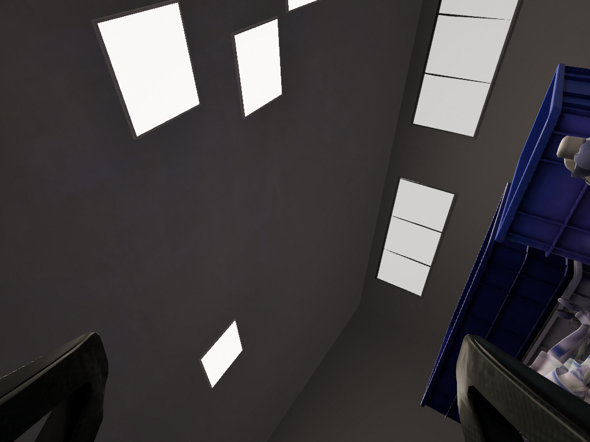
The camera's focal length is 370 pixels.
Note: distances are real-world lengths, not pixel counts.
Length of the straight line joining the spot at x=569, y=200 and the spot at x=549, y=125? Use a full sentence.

The Euclidean distance from the spot at x=569, y=200 to the spot at x=549, y=125 measures 187 mm.

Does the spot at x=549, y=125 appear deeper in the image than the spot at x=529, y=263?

No

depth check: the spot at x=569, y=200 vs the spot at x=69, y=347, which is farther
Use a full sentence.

Between the spot at x=569, y=200 and the spot at x=69, y=347, the one lying at greater depth is the spot at x=569, y=200.

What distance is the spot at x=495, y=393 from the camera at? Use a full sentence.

Seen from the camera, the spot at x=495, y=393 lies at a depth of 78 mm.

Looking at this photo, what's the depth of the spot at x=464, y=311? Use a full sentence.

The estimated depth of the spot at x=464, y=311 from the camera is 1422 mm.

